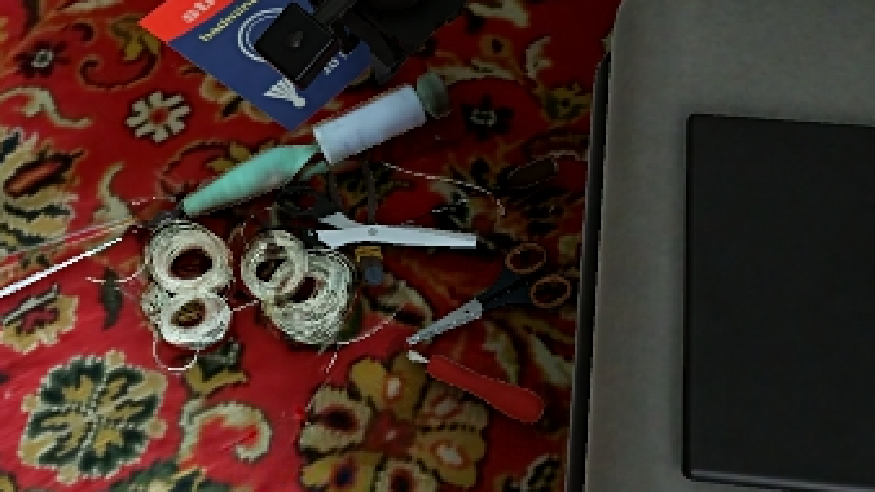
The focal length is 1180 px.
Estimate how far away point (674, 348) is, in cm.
53.7
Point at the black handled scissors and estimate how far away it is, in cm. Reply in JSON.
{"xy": [327, 208], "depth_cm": 82.1}
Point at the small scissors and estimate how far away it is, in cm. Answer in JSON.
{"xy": [462, 317], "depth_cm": 77.4}
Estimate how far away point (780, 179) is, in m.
0.578
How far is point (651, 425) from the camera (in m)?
0.519
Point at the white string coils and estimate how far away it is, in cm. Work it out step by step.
Position in the image: (324, 270)
Endpoints: (241, 270), (349, 310)
Span in the image = sqrt((349 - 241)^2 + (310 - 270)^2) = 115 px
Physical span ≈ 7.7 cm
Depth = focal length * physical span / span in the image = 1180 * 7.7 / 115 = 79.0 cm
